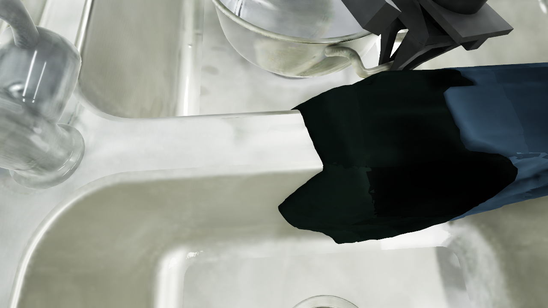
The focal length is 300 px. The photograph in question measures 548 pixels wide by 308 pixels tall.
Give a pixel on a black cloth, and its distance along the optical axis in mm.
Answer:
(385, 140), 168 mm

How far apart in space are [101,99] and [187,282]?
0.201 metres

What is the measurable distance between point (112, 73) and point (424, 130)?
0.855 ft

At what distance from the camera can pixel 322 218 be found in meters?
0.228

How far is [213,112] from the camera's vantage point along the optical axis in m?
0.420

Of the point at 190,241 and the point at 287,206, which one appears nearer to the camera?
the point at 287,206

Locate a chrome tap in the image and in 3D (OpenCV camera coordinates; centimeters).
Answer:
(42, 150), at (-12.9, -0.2, 16.6)

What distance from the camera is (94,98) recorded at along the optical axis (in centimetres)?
23.6

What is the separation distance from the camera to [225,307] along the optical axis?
12.23 inches

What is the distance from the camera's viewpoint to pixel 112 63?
0.271 m

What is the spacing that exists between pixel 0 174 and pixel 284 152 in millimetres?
180

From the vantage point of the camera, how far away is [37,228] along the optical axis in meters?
0.175

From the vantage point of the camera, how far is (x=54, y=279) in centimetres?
18.7

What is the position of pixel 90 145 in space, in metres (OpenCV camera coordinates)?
(-0.120, -0.006, 0.194)

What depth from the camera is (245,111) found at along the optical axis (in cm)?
42.4

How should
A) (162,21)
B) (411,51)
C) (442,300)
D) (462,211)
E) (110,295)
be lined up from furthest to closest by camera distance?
1. (162,21)
2. (442,300)
3. (411,51)
4. (110,295)
5. (462,211)

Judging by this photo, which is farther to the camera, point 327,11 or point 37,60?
point 327,11

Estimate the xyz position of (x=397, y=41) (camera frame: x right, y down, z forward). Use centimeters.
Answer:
(14.5, -13.2, 34.8)

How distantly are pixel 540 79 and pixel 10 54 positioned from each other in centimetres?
30.6
